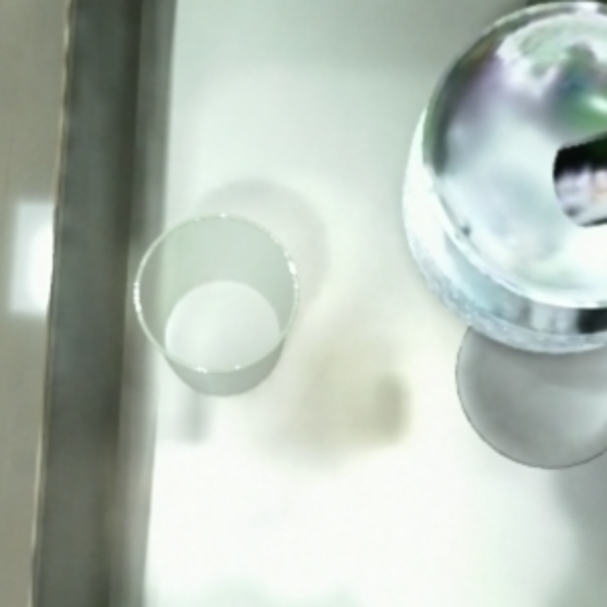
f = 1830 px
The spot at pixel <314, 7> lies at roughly 1.144m from the camera.
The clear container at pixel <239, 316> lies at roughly 1.094m from the camera.
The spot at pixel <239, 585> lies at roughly 1.064m from the camera.
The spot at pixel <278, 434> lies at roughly 1.083m from the camera.
